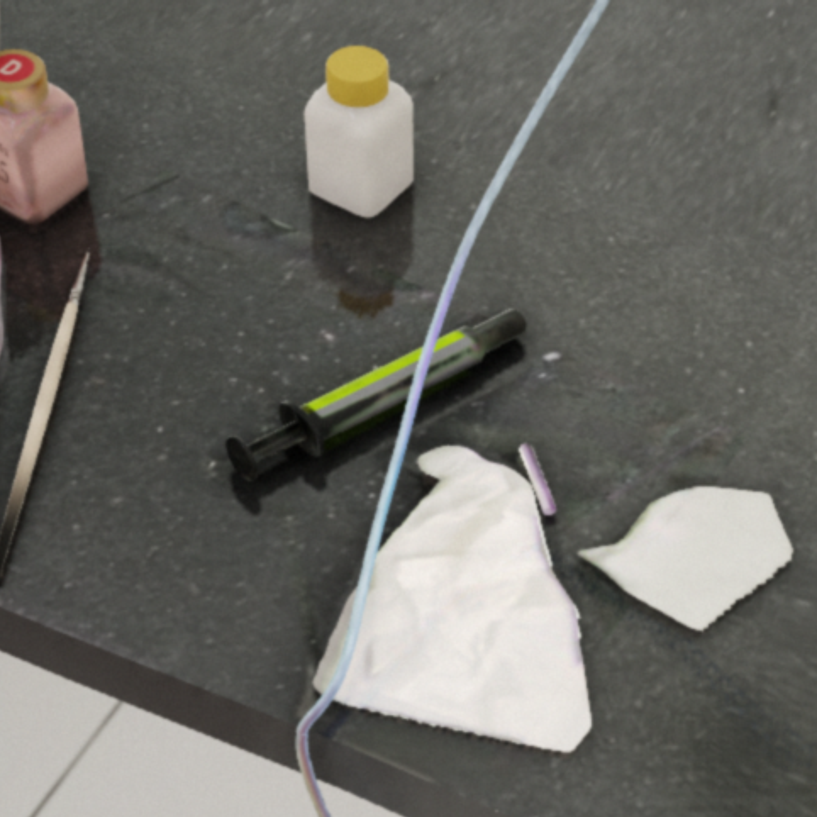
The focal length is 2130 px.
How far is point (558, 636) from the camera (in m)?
0.801
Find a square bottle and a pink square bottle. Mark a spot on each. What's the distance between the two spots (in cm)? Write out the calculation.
Square bottle: at (380, 151), depth ≈ 92.4 cm
Pink square bottle: at (21, 175), depth ≈ 91.5 cm
Difference in the image plane ≈ 15.4 cm
Depth difference = 92.4 - 91.5 = 0.9 cm
Straight-line distance = sqrt(difference in the image plane^2 + depth difference^2) = sqrt(15.4^2 + 0.9^2) = 15.4 cm
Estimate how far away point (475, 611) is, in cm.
80.6
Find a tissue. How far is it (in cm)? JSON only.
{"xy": [687, 548], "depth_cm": 83.1}
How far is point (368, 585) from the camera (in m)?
0.785
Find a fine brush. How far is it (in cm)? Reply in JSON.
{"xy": [60, 346], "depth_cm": 88.3}
